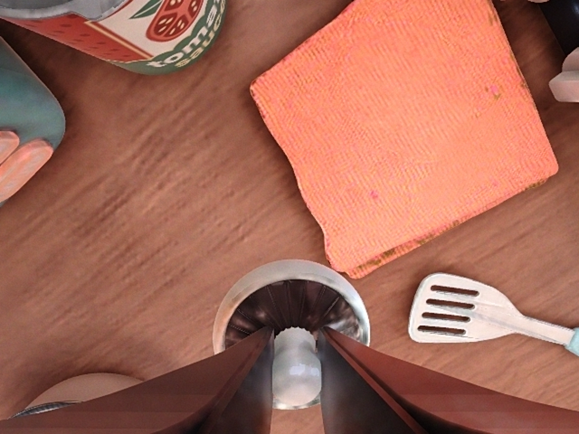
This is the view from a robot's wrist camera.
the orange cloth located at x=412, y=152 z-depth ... 0.159 m
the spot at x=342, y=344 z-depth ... 0.066 m
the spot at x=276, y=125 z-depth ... 0.157 m
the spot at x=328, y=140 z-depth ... 0.159 m
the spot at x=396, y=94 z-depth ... 0.154 m
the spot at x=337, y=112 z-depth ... 0.156 m
